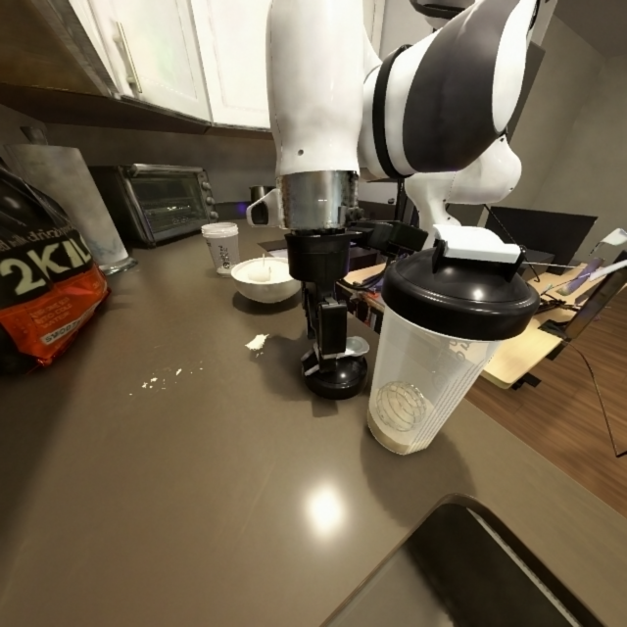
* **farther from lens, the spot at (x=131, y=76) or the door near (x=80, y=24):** The spot at (x=131, y=76).
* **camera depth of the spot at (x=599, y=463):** 105 cm.
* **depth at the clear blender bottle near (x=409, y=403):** 18 cm.
